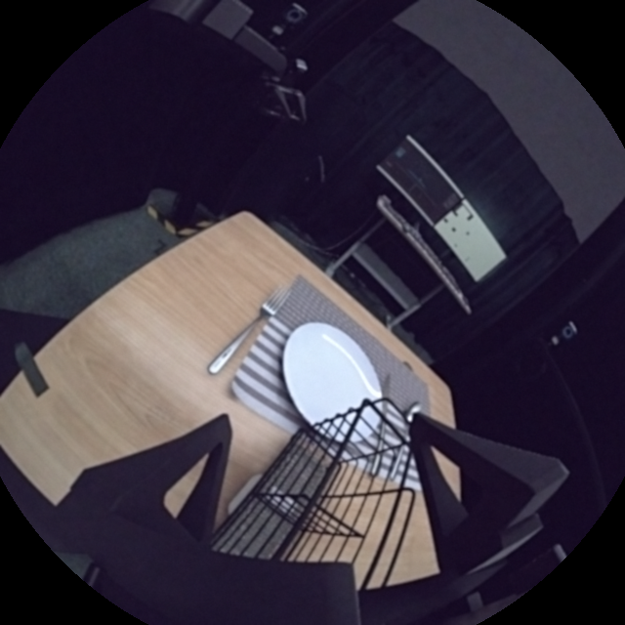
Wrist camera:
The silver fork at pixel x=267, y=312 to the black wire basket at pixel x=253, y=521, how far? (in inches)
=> Roughly 11.5 inches
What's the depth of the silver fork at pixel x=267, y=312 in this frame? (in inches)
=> Roughly 14.7 inches
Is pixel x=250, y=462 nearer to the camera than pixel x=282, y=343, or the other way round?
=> Pixel x=250, y=462
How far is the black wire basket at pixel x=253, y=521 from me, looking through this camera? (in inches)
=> Roughly 5.0 inches
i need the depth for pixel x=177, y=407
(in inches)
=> Roughly 8.3 inches
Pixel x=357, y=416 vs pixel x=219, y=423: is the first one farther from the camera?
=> Yep
